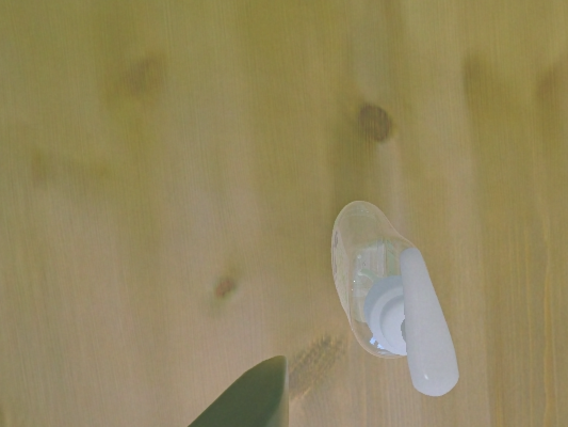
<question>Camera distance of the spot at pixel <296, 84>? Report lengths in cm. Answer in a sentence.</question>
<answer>The depth is 32.4 cm.</answer>
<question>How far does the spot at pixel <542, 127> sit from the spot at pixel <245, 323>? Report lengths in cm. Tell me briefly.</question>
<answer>Straight line: 23.8 cm.</answer>
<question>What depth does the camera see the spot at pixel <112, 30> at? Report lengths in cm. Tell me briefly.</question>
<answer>Looks like 32.5 cm.</answer>
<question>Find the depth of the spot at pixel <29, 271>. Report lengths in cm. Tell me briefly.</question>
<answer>Approximately 33.9 cm.</answer>
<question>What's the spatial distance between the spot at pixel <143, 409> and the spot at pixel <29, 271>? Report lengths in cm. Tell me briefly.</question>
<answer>About 12.1 cm.</answer>
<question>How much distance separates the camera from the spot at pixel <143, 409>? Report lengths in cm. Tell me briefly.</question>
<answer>Maybe 34.5 cm.</answer>
